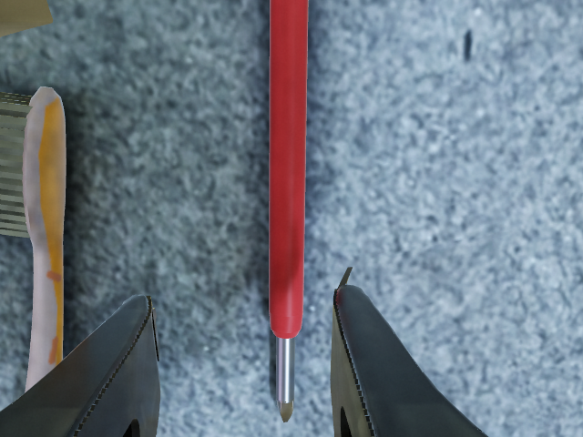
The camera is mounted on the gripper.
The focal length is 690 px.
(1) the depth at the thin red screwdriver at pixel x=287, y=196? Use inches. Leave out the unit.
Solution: 4.8
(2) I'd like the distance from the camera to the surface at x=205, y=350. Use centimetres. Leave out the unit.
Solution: 13.7
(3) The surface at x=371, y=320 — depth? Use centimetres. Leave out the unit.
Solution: 9.1
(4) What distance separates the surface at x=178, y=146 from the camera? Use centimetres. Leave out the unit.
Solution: 12.7
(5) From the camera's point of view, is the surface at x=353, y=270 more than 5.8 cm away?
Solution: yes
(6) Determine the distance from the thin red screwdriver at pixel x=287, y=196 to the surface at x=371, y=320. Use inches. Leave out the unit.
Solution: 1.5
